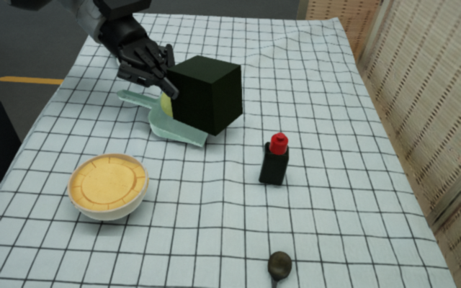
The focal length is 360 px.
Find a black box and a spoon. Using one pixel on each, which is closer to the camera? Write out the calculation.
Black box: pixel (207, 91), depth ≈ 59.0 cm
Spoon: pixel (278, 271), depth ≈ 50.9 cm
Compare the depths: 50.9 < 59.0
Closer to the camera: spoon
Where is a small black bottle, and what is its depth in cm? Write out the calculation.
Pixel: (273, 176)
Opposite edges: (261, 161), (287, 166)
Span in pixels = √((287 - 261)² + (166 - 161)²) = 26 px
Real span ≈ 4.3 cm
Distance = focal length × real span / span in pixels = 360 × 4.3 / 26 = 59.5 cm
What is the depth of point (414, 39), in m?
0.892
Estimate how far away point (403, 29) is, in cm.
92.3
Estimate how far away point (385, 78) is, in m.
1.017
